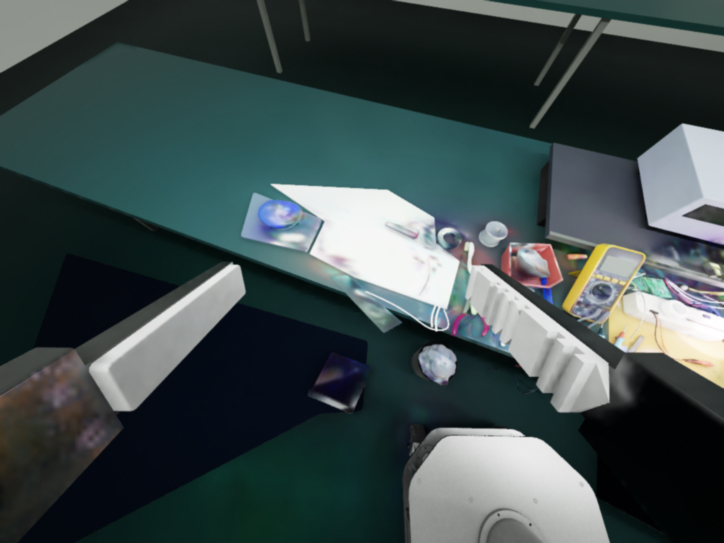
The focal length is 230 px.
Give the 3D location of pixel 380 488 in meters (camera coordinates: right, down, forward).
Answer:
(0.078, 0.937, 0.997)

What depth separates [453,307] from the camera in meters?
0.605

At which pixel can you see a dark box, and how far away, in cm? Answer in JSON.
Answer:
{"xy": [329, 387], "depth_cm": 107.0}

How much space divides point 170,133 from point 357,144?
71.5cm

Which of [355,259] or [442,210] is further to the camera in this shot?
[442,210]

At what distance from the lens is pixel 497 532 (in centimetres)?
64.2

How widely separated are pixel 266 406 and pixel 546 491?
1110 mm

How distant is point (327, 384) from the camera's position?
1.076 meters

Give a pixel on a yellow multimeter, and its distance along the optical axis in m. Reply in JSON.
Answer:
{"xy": [585, 298], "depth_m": 0.562}

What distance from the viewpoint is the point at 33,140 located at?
862 millimetres

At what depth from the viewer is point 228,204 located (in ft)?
2.431

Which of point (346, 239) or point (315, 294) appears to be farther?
point (315, 294)

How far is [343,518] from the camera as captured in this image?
95.8 cm

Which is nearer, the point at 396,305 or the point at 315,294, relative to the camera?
the point at 396,305

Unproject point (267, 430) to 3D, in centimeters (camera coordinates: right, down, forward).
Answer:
(-44.2, 74.3, 108.0)

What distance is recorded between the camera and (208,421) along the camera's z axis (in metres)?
1.094

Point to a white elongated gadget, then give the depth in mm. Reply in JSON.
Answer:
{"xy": [677, 307], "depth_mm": 548}

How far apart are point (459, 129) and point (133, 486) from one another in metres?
2.011

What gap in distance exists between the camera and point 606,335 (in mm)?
576

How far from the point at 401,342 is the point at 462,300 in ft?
2.305
